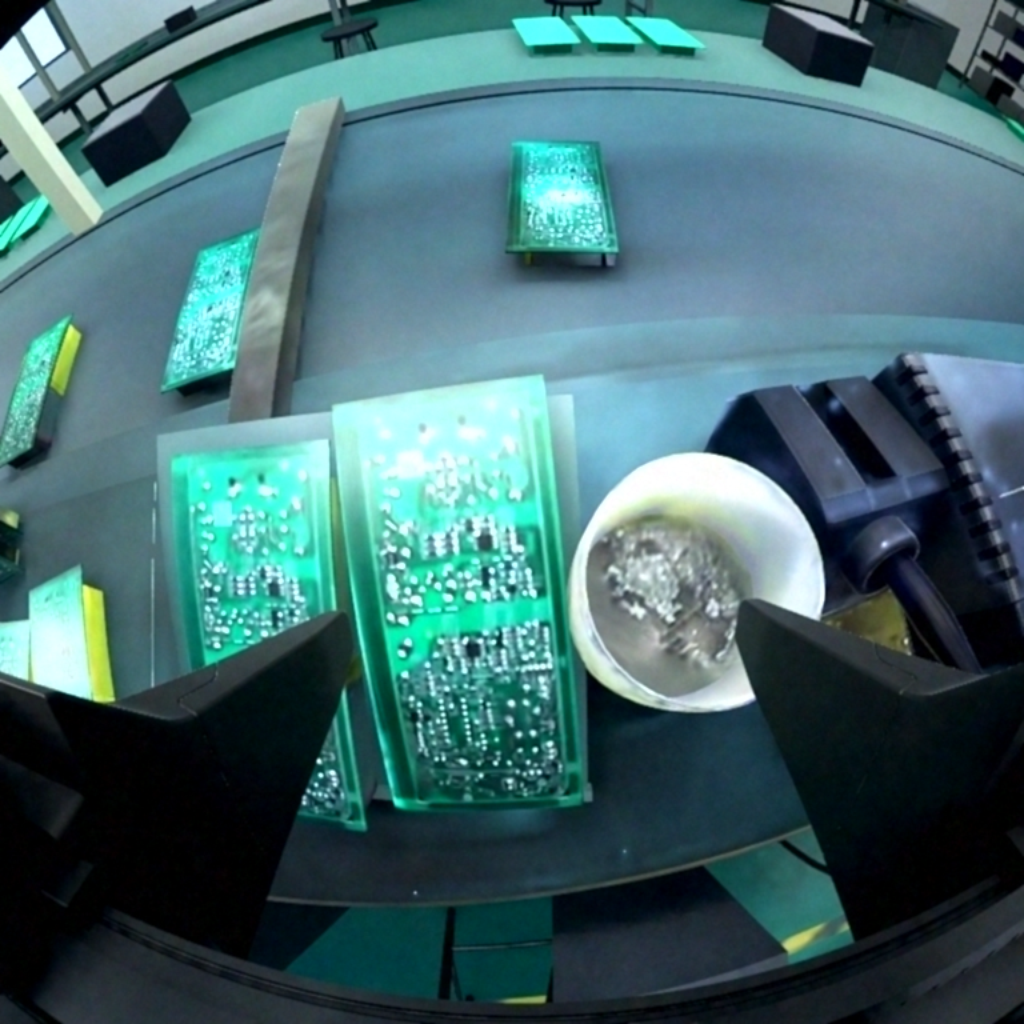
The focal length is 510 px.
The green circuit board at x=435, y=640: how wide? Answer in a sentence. The true width of the green circuit board at x=435, y=640 is 8.4 cm.
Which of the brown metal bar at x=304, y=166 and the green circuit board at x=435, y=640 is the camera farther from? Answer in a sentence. Between the green circuit board at x=435, y=640 and the brown metal bar at x=304, y=166, the one that lies farther from the camera is the brown metal bar.
